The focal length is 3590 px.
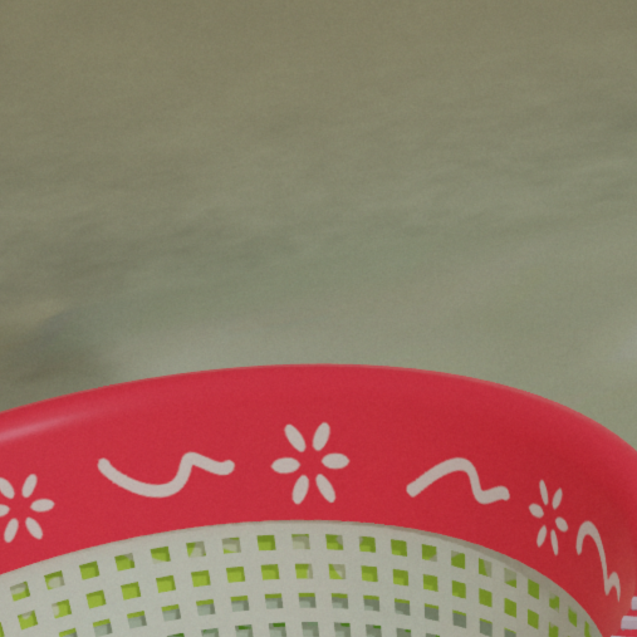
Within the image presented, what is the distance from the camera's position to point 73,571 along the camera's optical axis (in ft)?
1.861

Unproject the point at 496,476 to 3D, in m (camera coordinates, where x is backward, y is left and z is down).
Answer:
(-0.540, -0.027, 0.024)

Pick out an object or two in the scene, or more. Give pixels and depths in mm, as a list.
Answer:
- red rimmed sieve basket (488,493): 542 mm

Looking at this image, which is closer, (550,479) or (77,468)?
(550,479)

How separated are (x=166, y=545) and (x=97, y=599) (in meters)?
0.014

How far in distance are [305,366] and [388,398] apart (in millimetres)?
17

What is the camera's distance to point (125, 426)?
56.5cm

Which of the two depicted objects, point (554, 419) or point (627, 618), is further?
point (554, 419)

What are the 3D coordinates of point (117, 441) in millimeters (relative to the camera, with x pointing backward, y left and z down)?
(-565, 32, 19)

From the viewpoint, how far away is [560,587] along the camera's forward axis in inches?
20.79

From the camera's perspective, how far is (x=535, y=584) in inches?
21.30

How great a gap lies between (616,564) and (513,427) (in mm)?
37

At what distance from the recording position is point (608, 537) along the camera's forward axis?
1.677 ft

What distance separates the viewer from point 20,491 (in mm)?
563

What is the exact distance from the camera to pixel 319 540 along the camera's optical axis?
56.4cm

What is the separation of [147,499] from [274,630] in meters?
0.030

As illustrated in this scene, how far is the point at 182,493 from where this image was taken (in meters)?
0.566
